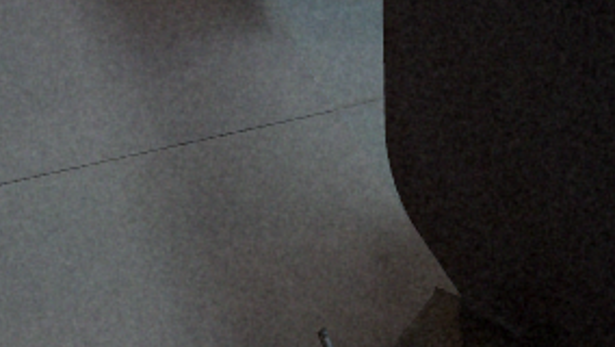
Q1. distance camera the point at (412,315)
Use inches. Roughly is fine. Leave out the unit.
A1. 20

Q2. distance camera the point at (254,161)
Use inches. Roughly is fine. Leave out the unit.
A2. 24

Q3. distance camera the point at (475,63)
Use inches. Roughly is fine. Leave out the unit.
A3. 16

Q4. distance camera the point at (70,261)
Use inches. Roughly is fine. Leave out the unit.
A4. 21

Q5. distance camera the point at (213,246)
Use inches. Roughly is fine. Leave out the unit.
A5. 21

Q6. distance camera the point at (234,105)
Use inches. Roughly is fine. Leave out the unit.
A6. 25

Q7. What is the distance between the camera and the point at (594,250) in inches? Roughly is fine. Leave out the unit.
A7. 14

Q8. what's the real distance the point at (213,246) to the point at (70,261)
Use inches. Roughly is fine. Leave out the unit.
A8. 3

